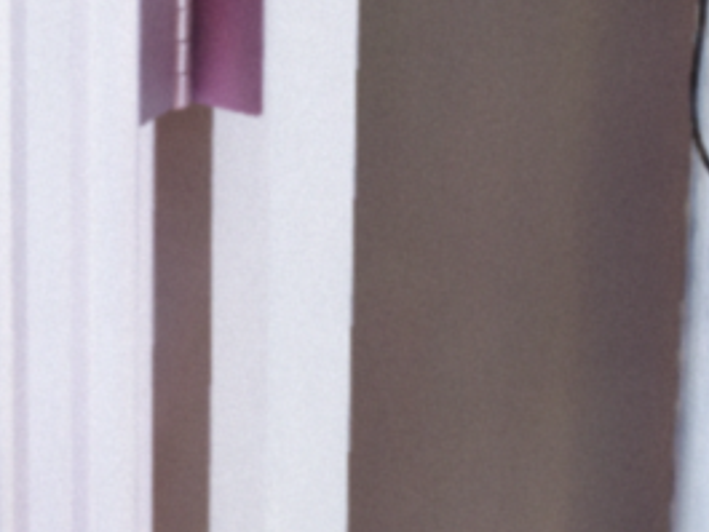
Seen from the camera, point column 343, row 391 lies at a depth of 2.76 m.
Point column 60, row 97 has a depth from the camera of 2.53 m.
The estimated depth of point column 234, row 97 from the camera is 2.61 m.
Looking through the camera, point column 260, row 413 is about 2.68 m away.
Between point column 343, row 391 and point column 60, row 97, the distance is 0.30 m.
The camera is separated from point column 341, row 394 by 2.76 m.
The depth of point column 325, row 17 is 2.63 m.
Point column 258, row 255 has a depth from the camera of 2.64 m.
